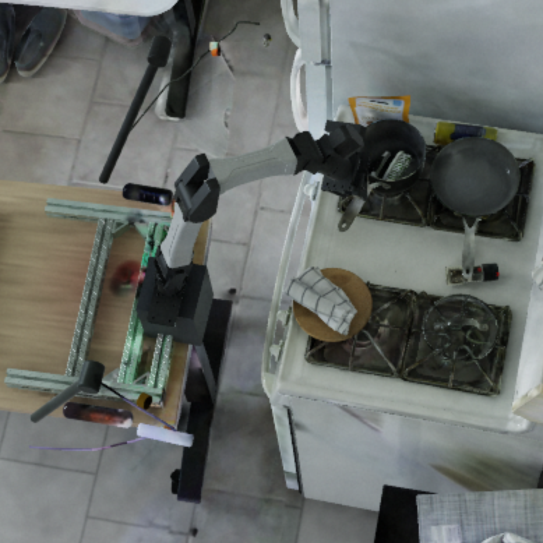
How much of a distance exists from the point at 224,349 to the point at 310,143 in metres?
1.23

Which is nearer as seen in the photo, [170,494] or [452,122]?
[452,122]

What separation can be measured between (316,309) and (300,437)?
455 millimetres

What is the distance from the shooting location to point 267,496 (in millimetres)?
3923

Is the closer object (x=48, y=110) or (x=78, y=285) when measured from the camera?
(x=78, y=285)

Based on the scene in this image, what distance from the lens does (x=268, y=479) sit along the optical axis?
394.4 centimetres

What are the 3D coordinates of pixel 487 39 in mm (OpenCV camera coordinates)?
(481, -515, 3082)

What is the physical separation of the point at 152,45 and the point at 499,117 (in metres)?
0.86

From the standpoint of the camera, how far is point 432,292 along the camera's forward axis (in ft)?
10.42

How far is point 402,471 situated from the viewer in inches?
136.15

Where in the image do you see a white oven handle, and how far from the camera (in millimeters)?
(284,263), 3372 millimeters

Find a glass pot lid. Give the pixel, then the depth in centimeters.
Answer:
[455, 335], 306.6 centimeters

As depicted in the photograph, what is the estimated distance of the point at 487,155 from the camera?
3.26m

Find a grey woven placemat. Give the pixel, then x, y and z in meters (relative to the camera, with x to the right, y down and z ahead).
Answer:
[454,512], at (0.416, 0.549, 3.113)

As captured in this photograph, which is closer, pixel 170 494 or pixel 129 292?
pixel 129 292

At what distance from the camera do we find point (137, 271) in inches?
135.24

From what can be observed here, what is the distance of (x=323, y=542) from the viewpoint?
3857 mm

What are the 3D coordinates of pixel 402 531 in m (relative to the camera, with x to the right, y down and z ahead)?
(0.299, 0.591, 3.111)

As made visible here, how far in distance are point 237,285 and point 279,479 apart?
632mm

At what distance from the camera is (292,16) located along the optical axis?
10.647 feet
